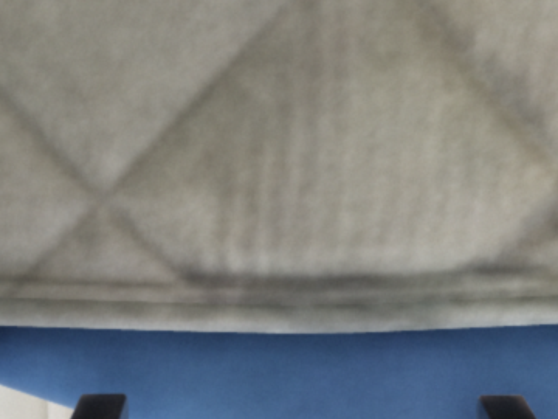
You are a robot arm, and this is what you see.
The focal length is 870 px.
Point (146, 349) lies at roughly 6.0 inches from the camera.
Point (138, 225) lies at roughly 5.4 inches from the camera.
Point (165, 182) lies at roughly 5.3 inches from the camera.
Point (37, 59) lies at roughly 5.1 inches from the camera.
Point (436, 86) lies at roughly 5.2 inches from the camera.
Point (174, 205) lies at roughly 5.3 inches from the camera.
